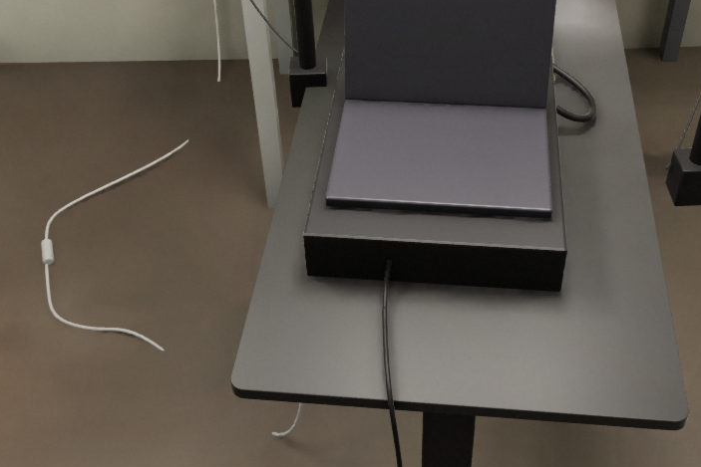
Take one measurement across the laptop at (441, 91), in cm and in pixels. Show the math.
Real span ≈ 32.9 cm
Opposite edges: (345, 88), (547, 95)
Apparent span = √((547 - 345)² + (95 - 88)²) = 202 px
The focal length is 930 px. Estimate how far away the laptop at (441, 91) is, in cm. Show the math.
Distance = focal length · real span / apparent span = 930 · 32.9 / 202 = 151.5 cm
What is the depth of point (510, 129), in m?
1.48
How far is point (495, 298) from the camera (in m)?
1.35
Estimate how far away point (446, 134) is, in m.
1.47
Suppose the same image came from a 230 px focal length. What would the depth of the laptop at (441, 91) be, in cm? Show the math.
Distance = focal length · real span / apparent span = 230 · 32.9 / 202 = 37.5 cm
